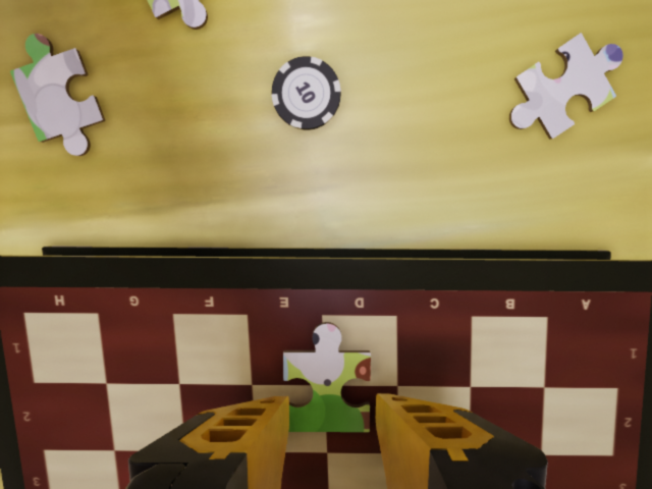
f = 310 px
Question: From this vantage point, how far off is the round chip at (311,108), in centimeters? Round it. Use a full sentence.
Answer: Measured from the camera, the round chip at (311,108) is 18 centimeters away.

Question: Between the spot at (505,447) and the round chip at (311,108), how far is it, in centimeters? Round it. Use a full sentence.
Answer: In the real scene, the round chip at (311,108) and the spot at (505,447) are separated by 17 centimeters, point to point.

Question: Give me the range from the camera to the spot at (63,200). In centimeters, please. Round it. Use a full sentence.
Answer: From the viewpoint of this photo, the spot at (63,200) is 19 centimeters away.

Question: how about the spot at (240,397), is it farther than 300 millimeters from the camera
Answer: no

